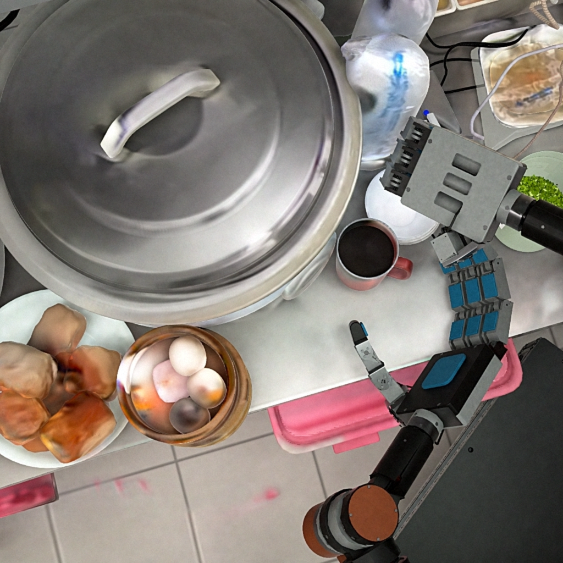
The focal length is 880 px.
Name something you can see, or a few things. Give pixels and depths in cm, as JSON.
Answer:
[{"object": "rice cooker lid", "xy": [134, 154], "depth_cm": 100.1}, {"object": "large silver rice cooker", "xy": [216, 299], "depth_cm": 101.3}, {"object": "steamer basket", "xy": [173, 392], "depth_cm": 108.4}]

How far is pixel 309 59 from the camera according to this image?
1.040 m

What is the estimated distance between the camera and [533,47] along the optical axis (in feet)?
4.238

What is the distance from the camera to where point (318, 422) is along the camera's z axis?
57.57 inches

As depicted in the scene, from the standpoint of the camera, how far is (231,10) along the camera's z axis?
1.043 m

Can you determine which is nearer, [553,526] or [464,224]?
[464,224]

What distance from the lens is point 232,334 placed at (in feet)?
4.148

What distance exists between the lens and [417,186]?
105.3cm

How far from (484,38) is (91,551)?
1.372 metres

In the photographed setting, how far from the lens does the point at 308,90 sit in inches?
40.42

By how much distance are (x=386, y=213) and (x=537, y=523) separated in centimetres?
71.7

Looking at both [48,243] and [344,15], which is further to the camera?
[344,15]

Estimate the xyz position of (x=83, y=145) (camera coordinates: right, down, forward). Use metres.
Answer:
(-0.225, -0.155, 1.003)

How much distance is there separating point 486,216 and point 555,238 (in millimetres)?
82

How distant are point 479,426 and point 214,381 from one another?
29.99 inches

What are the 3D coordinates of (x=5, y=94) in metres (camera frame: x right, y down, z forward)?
(-0.324, -0.219, 1.039)

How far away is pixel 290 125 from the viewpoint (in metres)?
1.014

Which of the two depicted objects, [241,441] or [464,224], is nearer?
[464,224]
